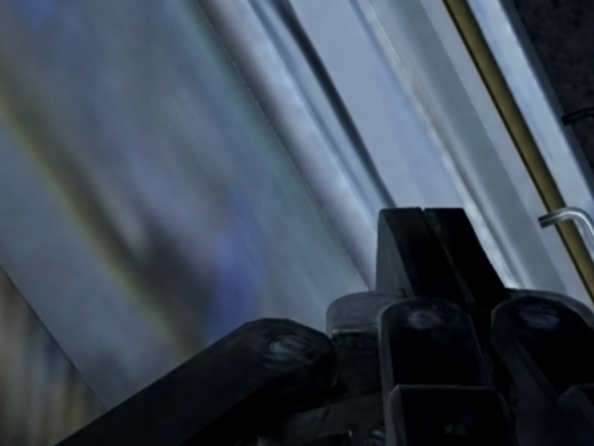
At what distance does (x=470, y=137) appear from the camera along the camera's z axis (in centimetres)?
51.0

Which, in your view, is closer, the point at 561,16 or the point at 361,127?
the point at 361,127

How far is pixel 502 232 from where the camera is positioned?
0.480 metres

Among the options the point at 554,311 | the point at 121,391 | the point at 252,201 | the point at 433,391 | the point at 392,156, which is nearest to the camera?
the point at 433,391

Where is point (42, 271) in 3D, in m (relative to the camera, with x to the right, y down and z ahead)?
(-0.040, 0.008, 0.153)

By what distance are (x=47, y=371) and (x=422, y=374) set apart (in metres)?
0.050

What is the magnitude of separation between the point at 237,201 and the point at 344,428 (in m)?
0.120

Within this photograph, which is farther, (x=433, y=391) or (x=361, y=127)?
(x=361, y=127)

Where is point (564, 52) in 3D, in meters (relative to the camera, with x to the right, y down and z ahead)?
(0.258, -0.165, 0.950)

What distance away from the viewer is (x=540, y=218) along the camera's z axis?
677 millimetres

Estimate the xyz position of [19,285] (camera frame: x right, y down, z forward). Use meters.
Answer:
(-0.042, 0.009, 0.146)

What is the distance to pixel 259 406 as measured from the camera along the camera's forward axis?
110mm

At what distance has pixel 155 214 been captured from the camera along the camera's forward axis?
19.4 centimetres

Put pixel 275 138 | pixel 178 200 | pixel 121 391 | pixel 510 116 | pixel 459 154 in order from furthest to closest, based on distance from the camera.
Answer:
pixel 510 116, pixel 459 154, pixel 275 138, pixel 178 200, pixel 121 391

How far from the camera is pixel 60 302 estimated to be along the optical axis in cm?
15.4

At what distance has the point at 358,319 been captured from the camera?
0.136 meters

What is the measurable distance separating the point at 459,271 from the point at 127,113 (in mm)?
87

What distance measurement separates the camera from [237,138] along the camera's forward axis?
0.250 meters

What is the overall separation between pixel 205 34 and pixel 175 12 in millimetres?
15

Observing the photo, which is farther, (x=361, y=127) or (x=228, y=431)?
(x=361, y=127)

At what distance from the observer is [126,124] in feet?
0.648

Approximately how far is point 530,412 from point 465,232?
0.148 feet
